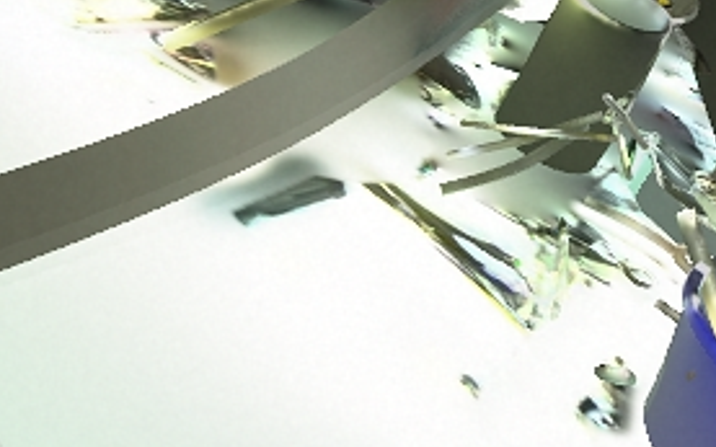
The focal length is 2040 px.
In this photo, does the surface at (704, 200) lie less than 250 centimeters from the point the shot was taken from? Reply YES or NO. -> YES
What is the Euclidean distance between the surface at (688, 324) and the surface at (541, 55)? Answer in cm. Answer in a sentence. -> A straight line from the surface at (688, 324) to the surface at (541, 55) would be 35 centimeters long.
If I'm looking through this camera, how far away is the surface at (694, 414)? Answer in cm. Answer in a sentence. -> In this image, the depth of the surface at (694, 414) is roughly 127 centimeters.
Please report the distance between the lens and the surface at (688, 324). Answer in cm. Answer in a sentence. -> The surface at (688, 324) is at a depth of 128 centimeters.
Depth reading at the surface at (595, 21)? Answer in cm. Answer in a sentence. -> In this image, the depth of the surface at (595, 21) is roughly 153 centimeters.
Estimate the distance between the camera and the surface at (634, 81). Answer in cm. Answer in a sentence. -> The surface at (634, 81) is at a depth of 156 centimeters.
Length of the straight line joining the surface at (704, 200) and the surface at (595, 21)? Answer in cm. Answer in a sentence. -> From the surface at (704, 200) to the surface at (595, 21) it is 17 centimeters.
